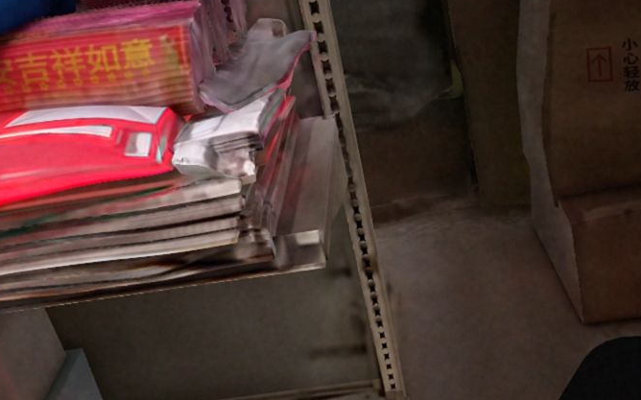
The depth of the brown cardboard box seen at <616, 91> minus the depth of the crumpled packaging seen at <246, 118> comes out to 487 mm.
The distance of the brown carton seen at <626, 234> from point <161, 93> is about 926 mm.
As the crow flies, the brown cardboard box seen at <616, 91> to the crumpled packaging seen at <246, 118> is 782 mm.
Point <593, 41> has a depth from the camera of 922 mm.
Looking through the camera, the brown carton seen at <626, 234> is about 1019 mm away.
With point <161, 93> set to zero depth, point <495, 94> sits at 925 mm.
Taking depth into account, point <271, 75> and point <342, 51> are 893 mm apart.
Along the camera's viewing axis, point <60, 164> is 432 mm out.
